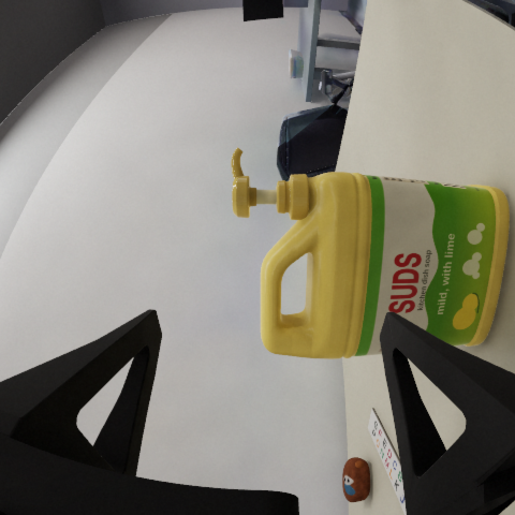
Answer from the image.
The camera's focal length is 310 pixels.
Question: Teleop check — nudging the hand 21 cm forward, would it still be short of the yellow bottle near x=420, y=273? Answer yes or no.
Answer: No

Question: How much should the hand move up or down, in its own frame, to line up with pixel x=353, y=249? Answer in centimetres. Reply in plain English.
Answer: The gripper's vertical error to pixel x=353, y=249, expressed in its own frame, is 1.8 cm down.

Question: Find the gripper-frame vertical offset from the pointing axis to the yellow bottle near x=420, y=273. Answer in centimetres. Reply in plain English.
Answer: The up/down move of the end effector in its own frame that lines it up with the yellow bottle near x=420, y=273 is 3.5 cm down.

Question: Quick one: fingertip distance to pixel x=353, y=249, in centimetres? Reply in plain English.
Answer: Pixel x=353, y=249 is located 11.4 cm from the end effector's fingertips.

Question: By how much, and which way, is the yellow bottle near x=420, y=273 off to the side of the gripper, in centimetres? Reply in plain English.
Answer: Measured sideways from the fingers, the position of the yellow bottle near x=420, y=273 is 11.3 cm right.

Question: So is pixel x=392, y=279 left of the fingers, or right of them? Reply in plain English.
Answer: With respect to the fingers, pixel x=392, y=279 is located on the right.

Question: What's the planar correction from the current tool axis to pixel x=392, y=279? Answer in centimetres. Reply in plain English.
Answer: To line the gripper up with pixel x=392, y=279 in its own frame, it should move 9.0 cm right and 3.9 cm down.

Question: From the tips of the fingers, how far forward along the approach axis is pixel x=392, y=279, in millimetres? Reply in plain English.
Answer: The forward offset of pixel x=392, y=279 from the gripper's fingertips along the gripper's pointing direction is 91 mm.

